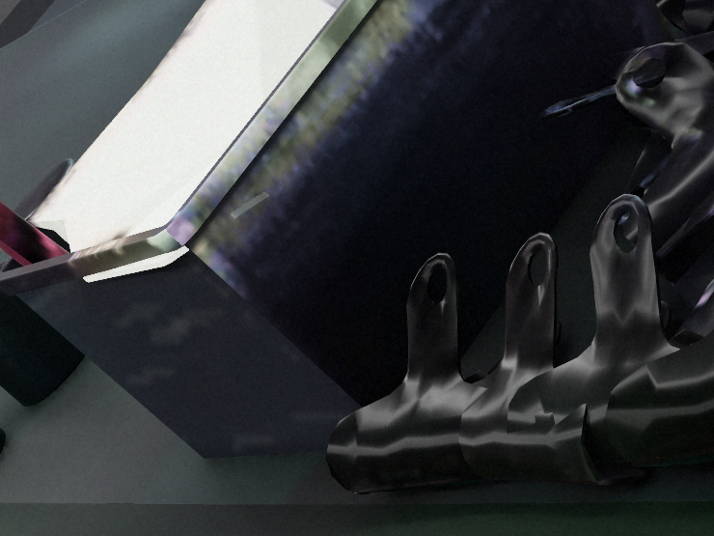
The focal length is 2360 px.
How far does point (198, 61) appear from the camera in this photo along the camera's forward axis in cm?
53.0

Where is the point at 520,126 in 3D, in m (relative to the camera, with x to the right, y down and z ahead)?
(0.033, -0.028, 0.473)

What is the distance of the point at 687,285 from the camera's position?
0.397 meters

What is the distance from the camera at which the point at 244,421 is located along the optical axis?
1.630 feet

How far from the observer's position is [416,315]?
0.424 m

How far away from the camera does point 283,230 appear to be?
44.6cm

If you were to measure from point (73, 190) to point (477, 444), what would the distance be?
0.161 meters

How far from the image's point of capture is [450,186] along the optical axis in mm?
464

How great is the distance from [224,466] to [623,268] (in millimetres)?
175

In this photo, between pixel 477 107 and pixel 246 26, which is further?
pixel 246 26

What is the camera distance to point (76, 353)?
26.62 inches

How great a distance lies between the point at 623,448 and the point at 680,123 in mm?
84

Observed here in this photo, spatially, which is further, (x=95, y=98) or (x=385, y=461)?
(x=95, y=98)

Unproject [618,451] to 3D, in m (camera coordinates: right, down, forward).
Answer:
(0.039, 0.027, 0.353)

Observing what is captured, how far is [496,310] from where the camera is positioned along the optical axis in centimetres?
46.7

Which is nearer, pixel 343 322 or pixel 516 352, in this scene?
pixel 516 352

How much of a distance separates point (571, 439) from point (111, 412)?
0.886 ft

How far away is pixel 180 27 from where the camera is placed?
92.9 cm

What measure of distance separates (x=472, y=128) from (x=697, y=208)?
0.256 feet

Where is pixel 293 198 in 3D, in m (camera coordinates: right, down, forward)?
(-0.012, -0.013, 0.447)

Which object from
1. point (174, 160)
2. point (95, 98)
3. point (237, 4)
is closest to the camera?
point (174, 160)

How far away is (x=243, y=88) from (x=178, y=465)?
3.65 inches

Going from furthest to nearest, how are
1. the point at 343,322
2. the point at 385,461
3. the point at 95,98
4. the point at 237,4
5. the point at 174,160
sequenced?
the point at 95,98
the point at 237,4
the point at 174,160
the point at 343,322
the point at 385,461
